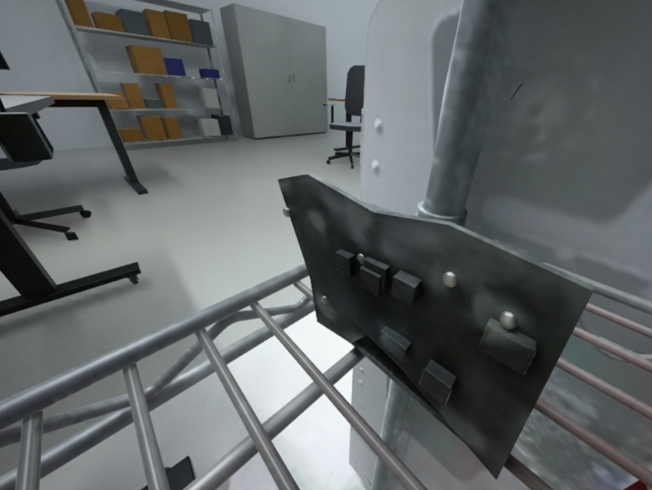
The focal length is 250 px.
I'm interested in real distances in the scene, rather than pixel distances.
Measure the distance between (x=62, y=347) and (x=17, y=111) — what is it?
0.875m

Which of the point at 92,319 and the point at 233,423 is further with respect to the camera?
the point at 92,319

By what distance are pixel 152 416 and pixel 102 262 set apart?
105.0 centimetres

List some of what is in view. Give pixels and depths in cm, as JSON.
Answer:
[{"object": "small dark circuit board", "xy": [477, 374], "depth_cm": 4.7}]

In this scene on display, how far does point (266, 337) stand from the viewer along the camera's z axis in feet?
0.386

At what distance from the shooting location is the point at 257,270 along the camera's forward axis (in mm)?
1373

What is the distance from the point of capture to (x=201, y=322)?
3.69 inches

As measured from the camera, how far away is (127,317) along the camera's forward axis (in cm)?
113.0

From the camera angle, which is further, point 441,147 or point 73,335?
point 73,335

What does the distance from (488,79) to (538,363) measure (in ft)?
0.434

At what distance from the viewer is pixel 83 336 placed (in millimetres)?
1059

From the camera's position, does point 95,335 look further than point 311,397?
Yes

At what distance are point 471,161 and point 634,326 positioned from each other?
0.329ft

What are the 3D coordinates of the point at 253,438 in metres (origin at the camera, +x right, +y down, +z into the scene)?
(-0.017, 0.048, 0.065)

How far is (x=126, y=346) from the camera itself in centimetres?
8.5

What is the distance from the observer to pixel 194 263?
145.2 cm

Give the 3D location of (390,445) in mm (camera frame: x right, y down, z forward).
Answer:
(87, 257, 314)

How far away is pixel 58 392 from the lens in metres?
0.076
